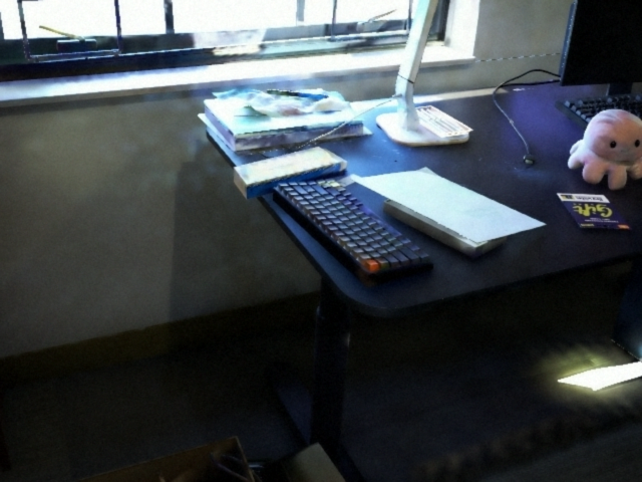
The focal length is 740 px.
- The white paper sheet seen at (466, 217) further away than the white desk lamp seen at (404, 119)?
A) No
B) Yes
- A
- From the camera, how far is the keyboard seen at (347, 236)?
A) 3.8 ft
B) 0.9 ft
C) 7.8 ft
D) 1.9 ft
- A
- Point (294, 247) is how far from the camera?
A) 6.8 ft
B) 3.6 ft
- A
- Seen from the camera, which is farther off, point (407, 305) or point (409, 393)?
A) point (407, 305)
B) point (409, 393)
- B
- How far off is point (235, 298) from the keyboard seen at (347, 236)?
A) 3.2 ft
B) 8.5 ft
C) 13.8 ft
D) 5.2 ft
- A
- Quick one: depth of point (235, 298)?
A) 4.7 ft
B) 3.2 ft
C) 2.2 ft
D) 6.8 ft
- D
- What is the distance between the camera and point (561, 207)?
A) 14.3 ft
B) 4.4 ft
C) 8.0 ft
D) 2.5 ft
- B
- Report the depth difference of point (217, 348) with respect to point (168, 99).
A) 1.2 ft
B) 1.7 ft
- A
